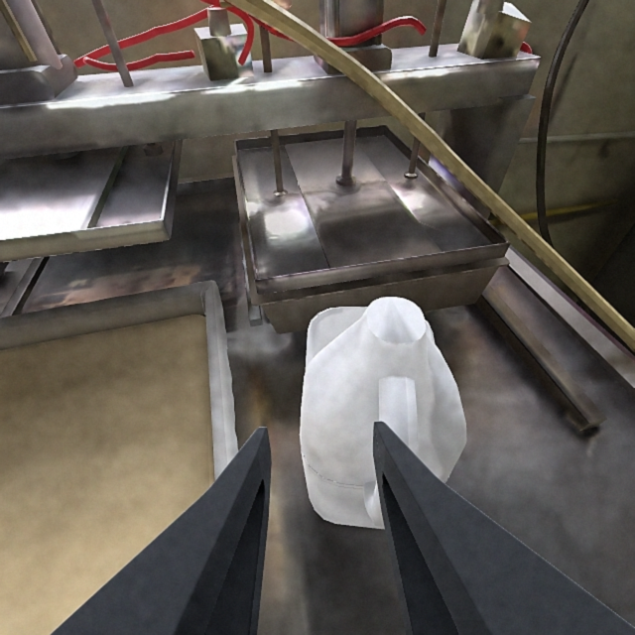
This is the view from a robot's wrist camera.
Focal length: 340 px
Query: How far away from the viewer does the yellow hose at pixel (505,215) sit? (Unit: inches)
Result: 17.6 inches
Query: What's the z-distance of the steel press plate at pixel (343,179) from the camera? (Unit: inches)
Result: 23.3 inches
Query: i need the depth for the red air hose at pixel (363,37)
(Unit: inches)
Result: 16.5 inches
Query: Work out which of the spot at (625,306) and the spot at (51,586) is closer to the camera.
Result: the spot at (51,586)
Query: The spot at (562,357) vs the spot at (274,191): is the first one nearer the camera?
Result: yes
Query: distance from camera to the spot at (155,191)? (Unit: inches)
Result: 16.7 inches
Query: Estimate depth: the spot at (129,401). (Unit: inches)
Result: 14.1 inches
